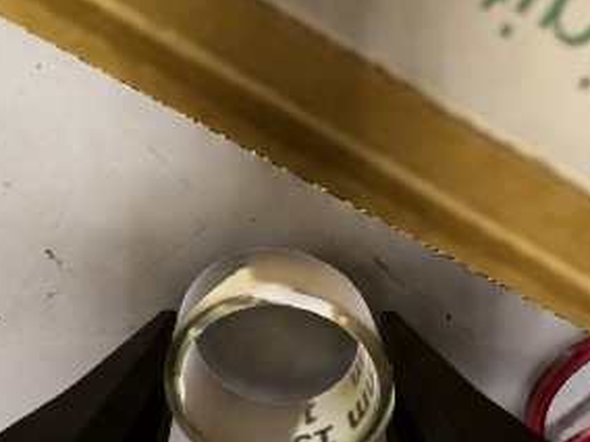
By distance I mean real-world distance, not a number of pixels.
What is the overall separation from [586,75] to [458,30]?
1.2cm

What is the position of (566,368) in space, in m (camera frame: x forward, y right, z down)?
(0.114, 0.063, 0.034)

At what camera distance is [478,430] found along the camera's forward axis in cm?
6.3

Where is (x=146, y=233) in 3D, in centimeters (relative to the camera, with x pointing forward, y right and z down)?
(10.9, -3.4, 0.2)

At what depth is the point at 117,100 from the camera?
0.323 ft

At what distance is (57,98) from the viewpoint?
9.8cm

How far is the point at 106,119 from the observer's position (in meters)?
0.100

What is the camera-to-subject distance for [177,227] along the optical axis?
108 mm

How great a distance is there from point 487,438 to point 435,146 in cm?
4.0

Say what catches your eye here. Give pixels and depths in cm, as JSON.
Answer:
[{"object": "tape roll", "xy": [239, 283], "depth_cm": 9.2}]

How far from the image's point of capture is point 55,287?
0.372 feet

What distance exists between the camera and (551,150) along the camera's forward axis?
0.044 m

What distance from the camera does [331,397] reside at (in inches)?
4.52

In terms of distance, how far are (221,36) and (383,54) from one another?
14mm
